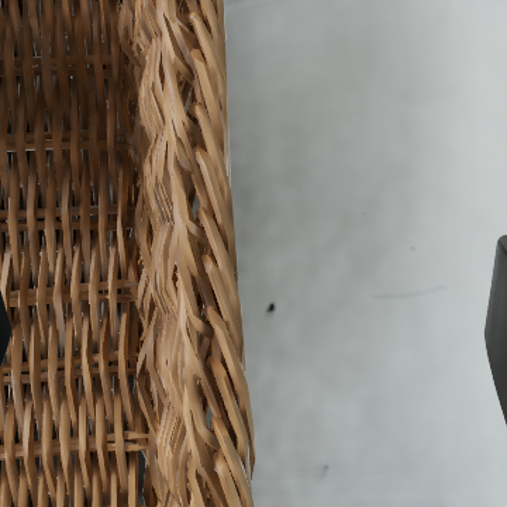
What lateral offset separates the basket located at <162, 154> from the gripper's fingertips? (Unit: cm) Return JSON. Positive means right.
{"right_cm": -2.9}

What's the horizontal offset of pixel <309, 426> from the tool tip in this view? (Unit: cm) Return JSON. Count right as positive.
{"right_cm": 0.9}

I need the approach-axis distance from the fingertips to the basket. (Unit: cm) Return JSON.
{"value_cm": 8.2}

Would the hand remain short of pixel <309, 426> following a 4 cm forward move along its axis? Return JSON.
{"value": true}

